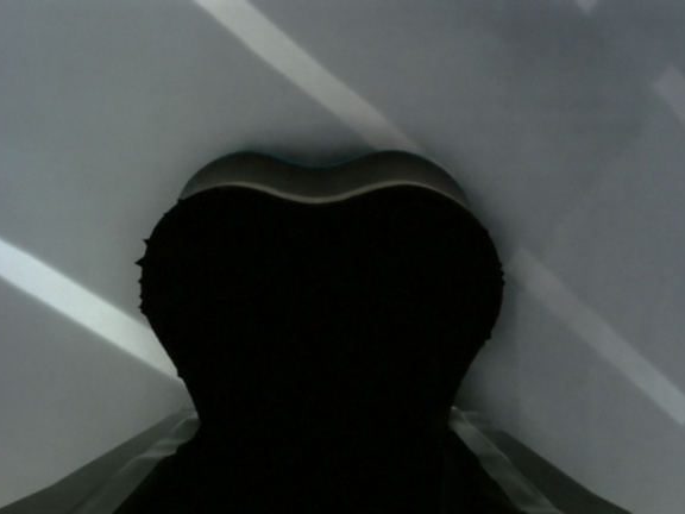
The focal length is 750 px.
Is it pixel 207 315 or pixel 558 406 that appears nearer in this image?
pixel 207 315

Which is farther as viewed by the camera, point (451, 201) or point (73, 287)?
point (73, 287)

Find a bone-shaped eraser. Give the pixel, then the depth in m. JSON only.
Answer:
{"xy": [356, 342], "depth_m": 0.083}

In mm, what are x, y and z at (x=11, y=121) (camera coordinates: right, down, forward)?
(-43, -18, 98)

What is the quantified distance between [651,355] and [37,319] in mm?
86

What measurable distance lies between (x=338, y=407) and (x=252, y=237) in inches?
0.87

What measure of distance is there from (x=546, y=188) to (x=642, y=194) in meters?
0.01

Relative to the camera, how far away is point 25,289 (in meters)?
0.10

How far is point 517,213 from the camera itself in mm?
99

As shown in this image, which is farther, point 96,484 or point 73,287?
point 73,287

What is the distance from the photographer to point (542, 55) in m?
0.09

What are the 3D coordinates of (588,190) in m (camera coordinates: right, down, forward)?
(0.032, -0.009, 0.098)

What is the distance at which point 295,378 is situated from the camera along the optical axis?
0.276 ft

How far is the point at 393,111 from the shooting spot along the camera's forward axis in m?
0.10

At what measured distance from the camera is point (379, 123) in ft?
0.32

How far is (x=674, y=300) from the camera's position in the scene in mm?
102

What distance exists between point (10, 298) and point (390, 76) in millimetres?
60

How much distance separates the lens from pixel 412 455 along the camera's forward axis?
0.285 feet
